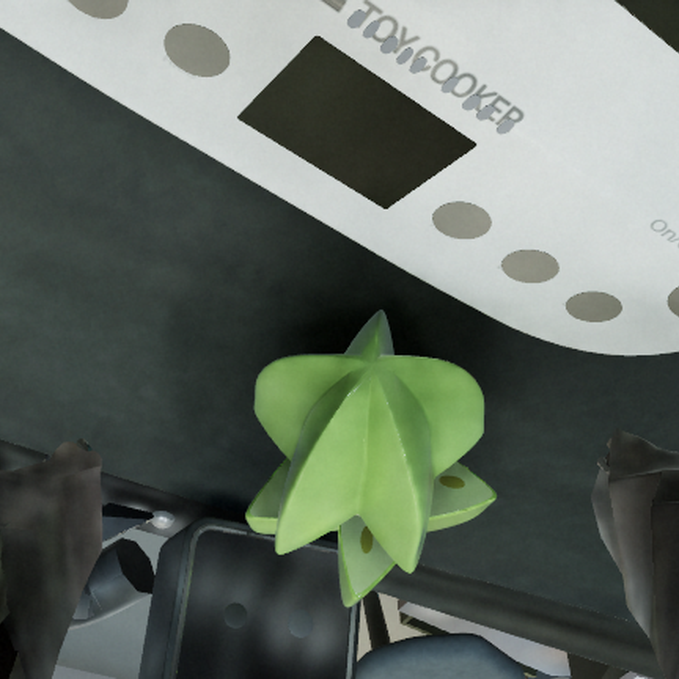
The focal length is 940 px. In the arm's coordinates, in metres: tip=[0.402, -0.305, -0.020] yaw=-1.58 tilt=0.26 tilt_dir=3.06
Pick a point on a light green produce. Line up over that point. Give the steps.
Light green produce: pixel (333, 439)
Going straight down, the gripper lands at: (346, 235)
Offset right in the image ≈ -0.002 m
Offset up in the image ≈ -0.027 m
Image right, in the arm's axes = (cos(yaw), sin(yaw)) = (cos(-1.58), sin(-1.58)) = (-0.009, -1.000)
Image up, in the arm's axes = (-sin(yaw), cos(yaw)) = (1.000, -0.009)
Move = offset right × image right + offset up × image up = -0.002 × (-0.009, -1.000) + (-0.027) × (1.000, -0.009) = (-0.027, 0.002) m
New position = tip + move = (0.402, -0.305) + (-0.027, 0.002) = (0.375, -0.303) m
Length of the move = √((-0.027)² + 0.002²) = 0.027 m
Already lined up (within 0.02 m)? 0.027 ≥ 0.02, so no
